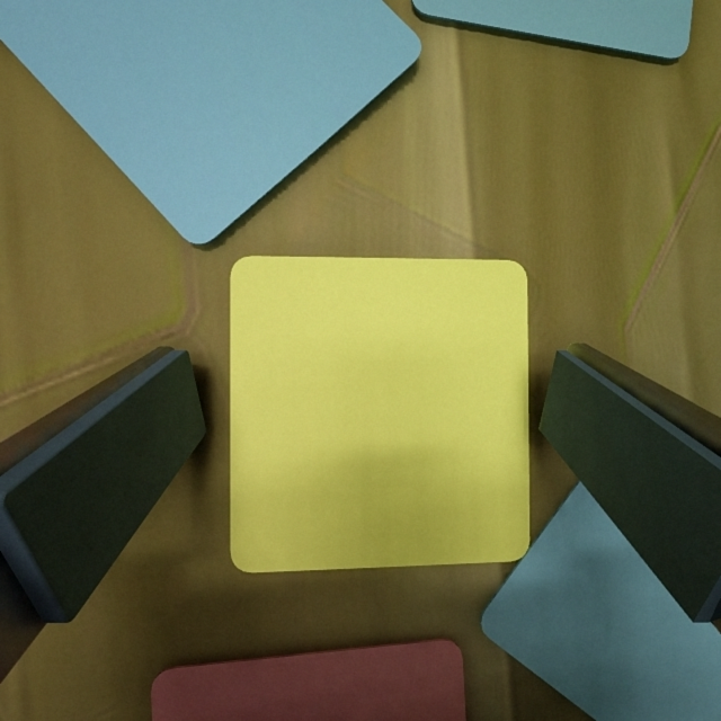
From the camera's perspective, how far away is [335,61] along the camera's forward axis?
0.287 feet

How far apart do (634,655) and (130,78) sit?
0.20 metres

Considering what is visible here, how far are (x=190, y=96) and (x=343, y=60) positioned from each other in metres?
0.04

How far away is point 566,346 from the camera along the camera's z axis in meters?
0.09

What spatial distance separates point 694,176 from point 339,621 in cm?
15.3

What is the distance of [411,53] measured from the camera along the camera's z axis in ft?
0.29

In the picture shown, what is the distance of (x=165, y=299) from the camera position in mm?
87

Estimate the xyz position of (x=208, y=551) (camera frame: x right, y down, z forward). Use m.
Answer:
(-0.038, 0.048, 0.087)

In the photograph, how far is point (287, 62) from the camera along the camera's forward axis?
0.286 feet

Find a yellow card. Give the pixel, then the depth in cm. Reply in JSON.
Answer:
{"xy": [404, 427], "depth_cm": 8.8}

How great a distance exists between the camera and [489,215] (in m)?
0.09

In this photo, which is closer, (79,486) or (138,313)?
(79,486)

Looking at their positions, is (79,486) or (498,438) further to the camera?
(498,438)

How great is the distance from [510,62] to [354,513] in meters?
0.13

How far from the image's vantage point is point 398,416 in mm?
88

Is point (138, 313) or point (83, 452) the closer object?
point (83, 452)

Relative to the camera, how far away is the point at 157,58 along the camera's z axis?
86 millimetres

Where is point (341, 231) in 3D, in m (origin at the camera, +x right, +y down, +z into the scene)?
(-0.005, -0.033, 0.090)
